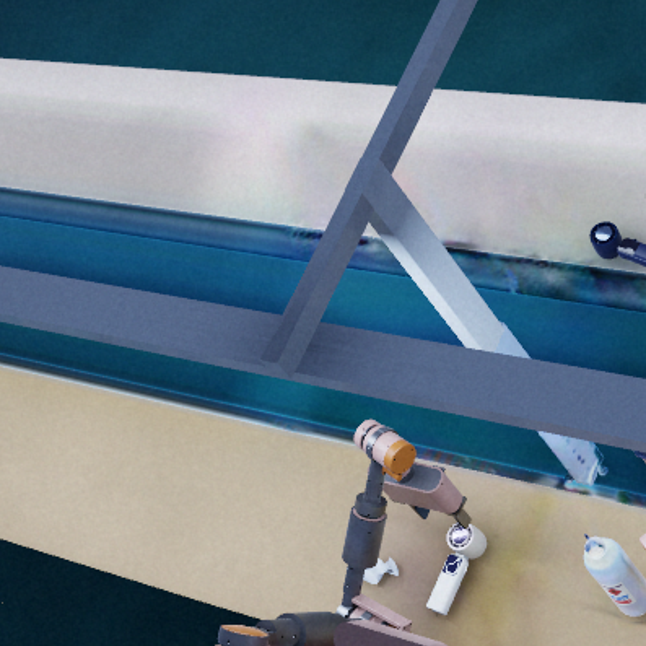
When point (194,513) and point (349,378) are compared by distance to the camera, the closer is point (349,378).
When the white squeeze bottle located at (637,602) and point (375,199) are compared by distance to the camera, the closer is point (375,199).
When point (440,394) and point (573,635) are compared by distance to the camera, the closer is point (440,394).
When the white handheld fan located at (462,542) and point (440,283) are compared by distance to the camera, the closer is point (440,283).
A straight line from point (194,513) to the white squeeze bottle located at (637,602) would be 0.97 m long.
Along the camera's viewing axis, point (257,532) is 3.36 m out.
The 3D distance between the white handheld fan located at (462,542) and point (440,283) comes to 0.64 m.
